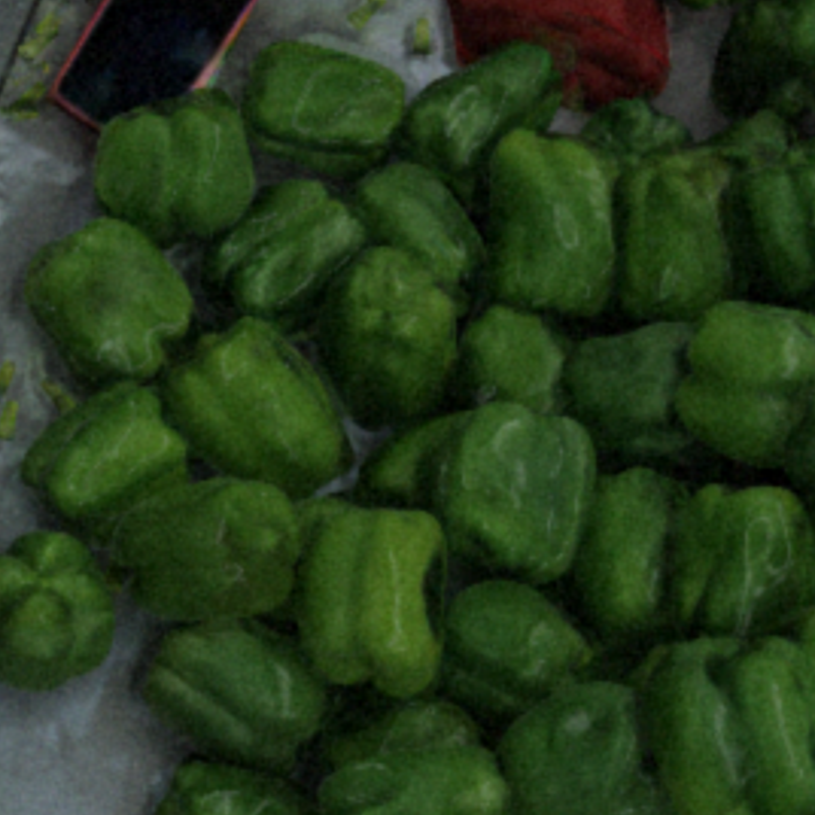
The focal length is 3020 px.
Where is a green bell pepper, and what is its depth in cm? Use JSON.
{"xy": [28, 618], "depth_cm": 157.9}
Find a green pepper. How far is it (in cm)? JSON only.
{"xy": [226, 402], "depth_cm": 166.7}
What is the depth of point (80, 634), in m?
1.598
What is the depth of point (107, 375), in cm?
169.4
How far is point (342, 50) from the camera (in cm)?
185.0
